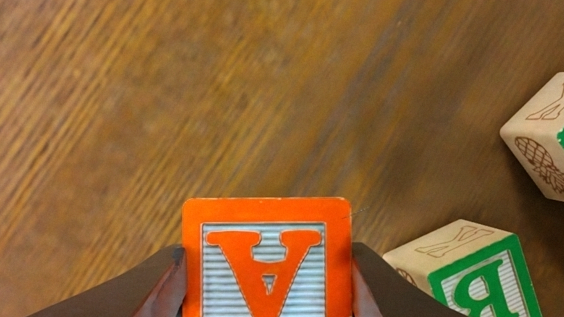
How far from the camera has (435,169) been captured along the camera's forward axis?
0.26 m

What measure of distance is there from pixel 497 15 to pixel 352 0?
4.8 cm

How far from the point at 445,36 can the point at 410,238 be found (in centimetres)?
6.2

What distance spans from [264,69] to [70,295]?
0.267 ft

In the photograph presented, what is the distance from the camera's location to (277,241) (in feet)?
0.50

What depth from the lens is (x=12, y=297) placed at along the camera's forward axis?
0.743 feet

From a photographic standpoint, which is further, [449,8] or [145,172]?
[449,8]

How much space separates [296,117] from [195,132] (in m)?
0.03

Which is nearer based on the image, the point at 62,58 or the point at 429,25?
the point at 62,58

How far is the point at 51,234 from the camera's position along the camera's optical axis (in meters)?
0.23

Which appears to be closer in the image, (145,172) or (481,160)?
(145,172)

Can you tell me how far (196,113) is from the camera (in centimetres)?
23.8

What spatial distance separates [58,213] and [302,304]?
99 millimetres

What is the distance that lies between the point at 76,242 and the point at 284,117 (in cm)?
6.7

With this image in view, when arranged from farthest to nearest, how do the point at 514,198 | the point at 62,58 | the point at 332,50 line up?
the point at 514,198 → the point at 332,50 → the point at 62,58

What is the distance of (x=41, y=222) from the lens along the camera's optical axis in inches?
8.95

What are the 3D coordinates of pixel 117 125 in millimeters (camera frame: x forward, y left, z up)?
(232, 44, 9)

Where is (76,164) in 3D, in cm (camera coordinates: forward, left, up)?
(22.9, 5.4, -0.1)

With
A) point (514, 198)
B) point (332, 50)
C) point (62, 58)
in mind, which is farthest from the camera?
point (514, 198)

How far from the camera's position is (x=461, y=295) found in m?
0.23

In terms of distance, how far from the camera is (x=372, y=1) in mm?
251

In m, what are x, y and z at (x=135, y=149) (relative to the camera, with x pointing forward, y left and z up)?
(0.233, 0.040, 0.002)

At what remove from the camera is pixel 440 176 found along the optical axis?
0.26 m
